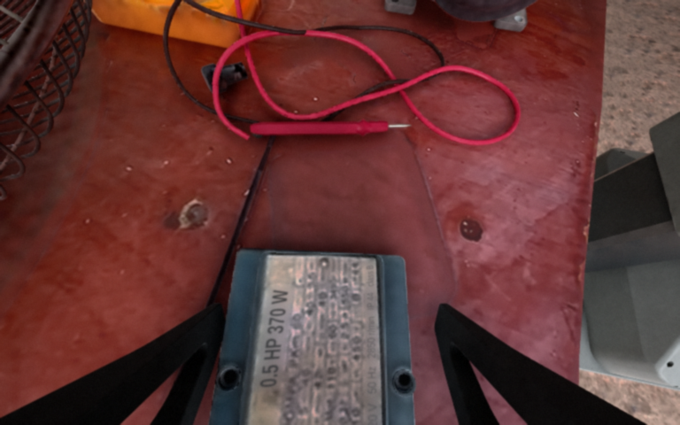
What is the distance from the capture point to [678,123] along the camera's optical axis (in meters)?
0.330

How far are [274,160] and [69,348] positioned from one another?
0.126 m

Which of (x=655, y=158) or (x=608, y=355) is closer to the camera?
(x=655, y=158)

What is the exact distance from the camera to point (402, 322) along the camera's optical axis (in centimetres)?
10.6

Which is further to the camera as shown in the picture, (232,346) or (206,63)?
(206,63)

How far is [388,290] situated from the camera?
0.110 metres

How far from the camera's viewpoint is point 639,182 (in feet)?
1.236

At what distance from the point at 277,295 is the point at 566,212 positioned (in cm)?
16.2

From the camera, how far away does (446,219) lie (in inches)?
5.64

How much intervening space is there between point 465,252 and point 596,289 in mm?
659

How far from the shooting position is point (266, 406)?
0.090m

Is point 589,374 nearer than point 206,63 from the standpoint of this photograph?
No

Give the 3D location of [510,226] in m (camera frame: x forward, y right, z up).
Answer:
(0.143, 0.094, -0.008)

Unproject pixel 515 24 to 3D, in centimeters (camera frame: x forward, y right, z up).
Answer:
(19.5, 13.1, 14.0)

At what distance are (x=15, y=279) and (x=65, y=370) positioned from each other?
0.052m

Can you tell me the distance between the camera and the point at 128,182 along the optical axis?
14.3 cm

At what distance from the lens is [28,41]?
0.299ft
